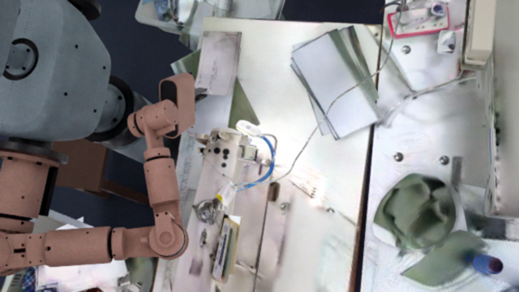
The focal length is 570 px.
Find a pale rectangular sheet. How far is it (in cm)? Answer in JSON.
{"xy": [222, 68], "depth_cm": 168.8}
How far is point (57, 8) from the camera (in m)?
1.178
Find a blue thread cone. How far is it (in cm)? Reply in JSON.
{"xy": [482, 260], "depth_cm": 137.3}
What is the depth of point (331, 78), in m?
1.605
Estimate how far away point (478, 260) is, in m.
1.400
